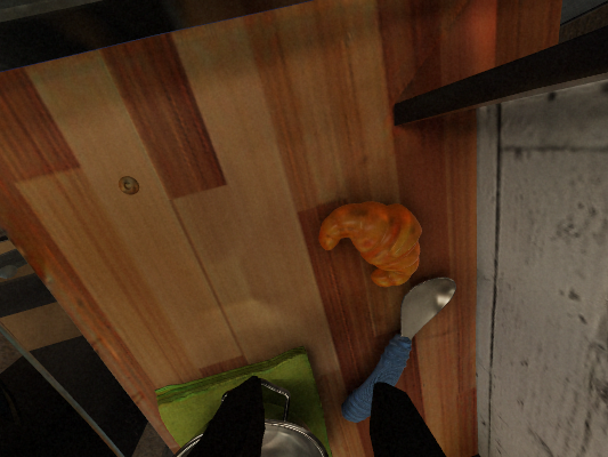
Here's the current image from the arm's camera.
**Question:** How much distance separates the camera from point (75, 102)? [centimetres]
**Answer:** 10.4 cm.

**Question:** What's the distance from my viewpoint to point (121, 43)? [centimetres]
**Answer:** 9.9 cm.

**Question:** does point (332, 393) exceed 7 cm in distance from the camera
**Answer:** Yes.

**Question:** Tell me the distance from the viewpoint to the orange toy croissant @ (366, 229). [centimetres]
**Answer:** 11.4 cm.

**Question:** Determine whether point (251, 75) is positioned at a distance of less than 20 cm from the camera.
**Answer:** Yes.

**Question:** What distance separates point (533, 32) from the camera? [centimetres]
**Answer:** 11.3 cm.

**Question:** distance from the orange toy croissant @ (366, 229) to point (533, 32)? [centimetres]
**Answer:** 12.9 cm.

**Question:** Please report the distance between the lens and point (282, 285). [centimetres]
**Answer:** 14.3 cm.

